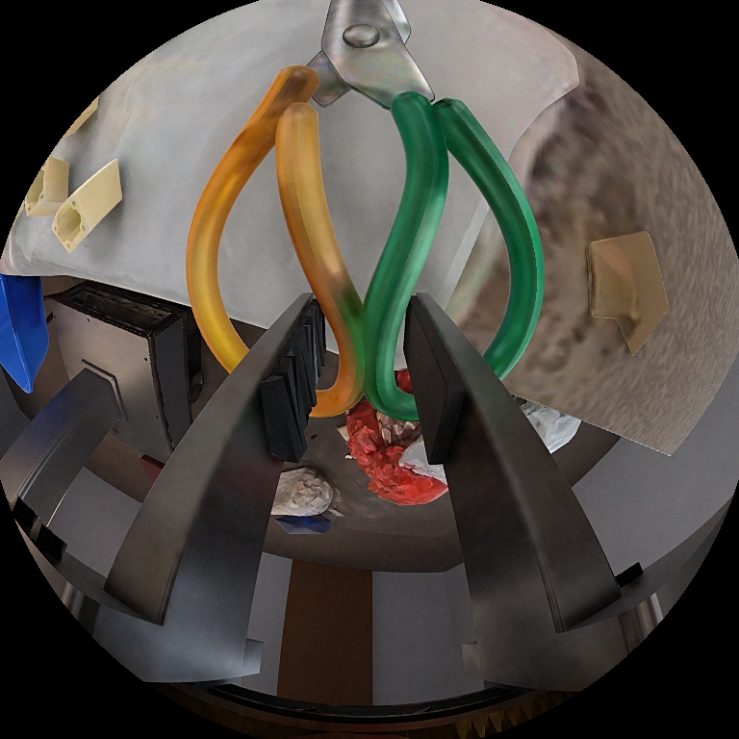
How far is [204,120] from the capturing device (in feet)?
0.219

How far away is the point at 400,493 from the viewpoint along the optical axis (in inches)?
34.78

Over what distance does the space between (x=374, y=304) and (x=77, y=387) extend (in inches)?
35.03

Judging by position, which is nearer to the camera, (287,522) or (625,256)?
(625,256)

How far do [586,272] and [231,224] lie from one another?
18.6 centimetres

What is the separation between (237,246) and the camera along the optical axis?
4.10 inches

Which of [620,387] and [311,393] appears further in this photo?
[620,387]

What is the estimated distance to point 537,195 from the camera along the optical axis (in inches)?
3.53

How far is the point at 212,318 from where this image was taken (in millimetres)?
71

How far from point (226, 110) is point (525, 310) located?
0.150 m

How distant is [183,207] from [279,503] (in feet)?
4.757

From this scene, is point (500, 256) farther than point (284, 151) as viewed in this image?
Yes

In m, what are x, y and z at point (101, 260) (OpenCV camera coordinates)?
(-0.171, -0.070, 0.096)

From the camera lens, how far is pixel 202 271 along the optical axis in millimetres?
63

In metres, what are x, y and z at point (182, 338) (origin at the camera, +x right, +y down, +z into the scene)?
(-0.519, -0.087, 0.607)

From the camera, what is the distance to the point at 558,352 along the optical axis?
0.135 m

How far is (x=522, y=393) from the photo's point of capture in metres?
0.152
